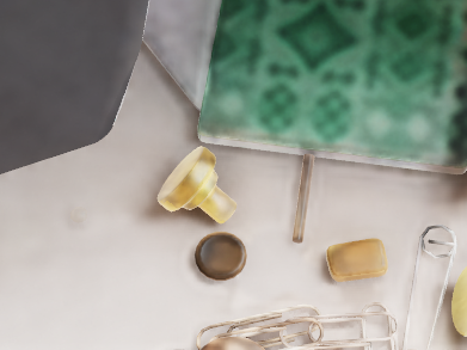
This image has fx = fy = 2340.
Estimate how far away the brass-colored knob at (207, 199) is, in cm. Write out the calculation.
True size: about 1.9 cm
Endpoints: (175, 167), (227, 219)
Size in pixels = sqrt((227 - 175)^2 + (219 - 167)^2) = 74 px
Distance = focal length * true size / size in pixels = 2340 * 1.9 / 74 = 60.1 cm
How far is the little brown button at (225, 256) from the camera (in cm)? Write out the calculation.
True size: about 1.3 cm
Endpoints: (194, 256), (246, 256)
Size in pixels = 246 - 194 = 52 px
Distance = focal length * true size / size in pixels = 2340 * 1.3 / 52 = 58.5 cm
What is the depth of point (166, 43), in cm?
59.2
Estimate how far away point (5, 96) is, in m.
0.290
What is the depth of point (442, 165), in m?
0.572
